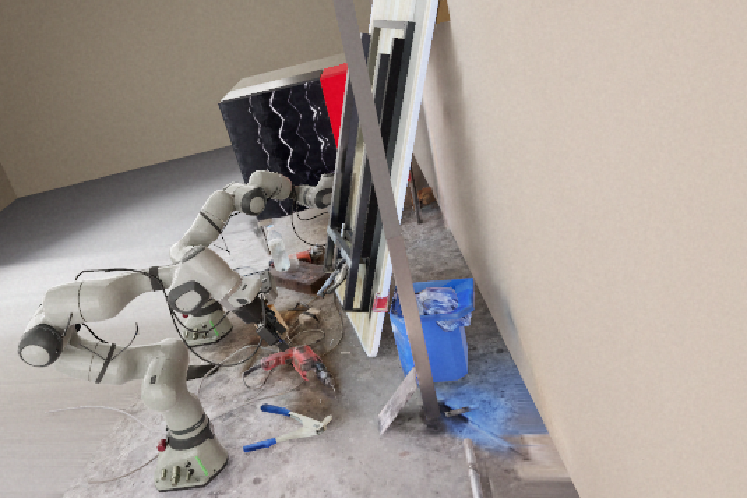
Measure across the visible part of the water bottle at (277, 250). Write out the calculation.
Physical span ≈ 19.7 cm
Edge pixels: (271, 230), (284, 270)
Apparent span = √((284 − 271)² + (270 − 230)²) = 42 px
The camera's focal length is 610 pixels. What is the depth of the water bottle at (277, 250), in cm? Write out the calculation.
Depth = focal length × physical span ÷ apparent span = 610 × 19.7 ÷ 42 = 286.1 cm
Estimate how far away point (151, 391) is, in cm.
156.7
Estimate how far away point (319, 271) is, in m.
2.69
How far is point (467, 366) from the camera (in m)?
1.93
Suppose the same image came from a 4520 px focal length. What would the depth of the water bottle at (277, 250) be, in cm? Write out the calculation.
Depth = focal length × physical span ÷ apparent span = 4520 × 19.7 ÷ 42 = 2120.1 cm
